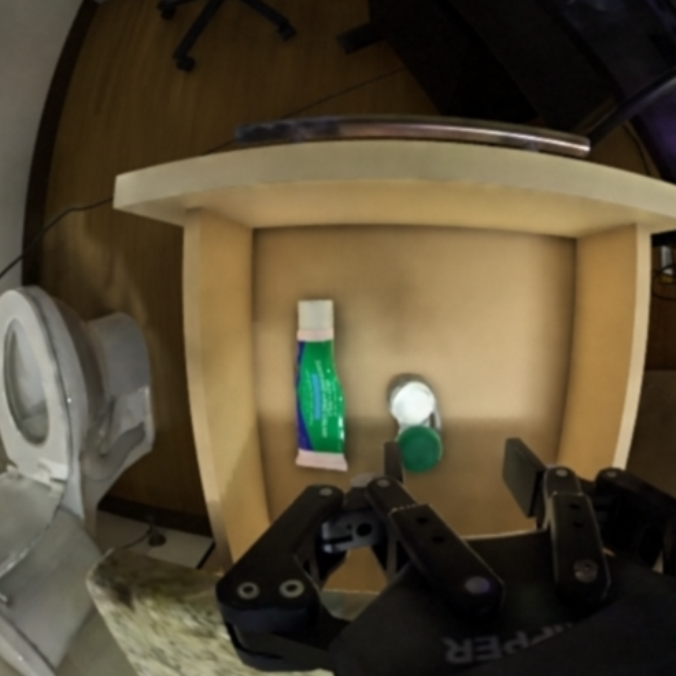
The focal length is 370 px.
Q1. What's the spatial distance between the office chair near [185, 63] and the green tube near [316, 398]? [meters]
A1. 1.187 meters

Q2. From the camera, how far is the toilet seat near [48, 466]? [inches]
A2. 25.7 inches

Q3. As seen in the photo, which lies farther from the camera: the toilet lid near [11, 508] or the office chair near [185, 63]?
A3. the office chair

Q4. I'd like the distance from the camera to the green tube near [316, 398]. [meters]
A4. 0.247 meters

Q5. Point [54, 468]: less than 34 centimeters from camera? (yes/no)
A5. no

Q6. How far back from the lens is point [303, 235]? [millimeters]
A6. 247 millimeters

